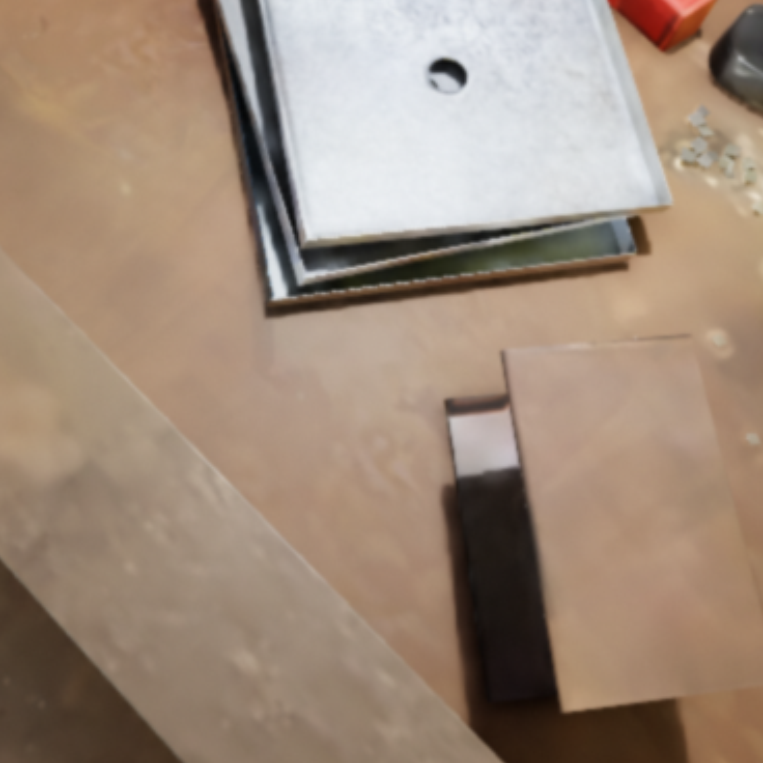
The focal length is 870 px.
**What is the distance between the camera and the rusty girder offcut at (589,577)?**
38.8 cm

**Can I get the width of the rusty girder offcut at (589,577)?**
14.0 cm

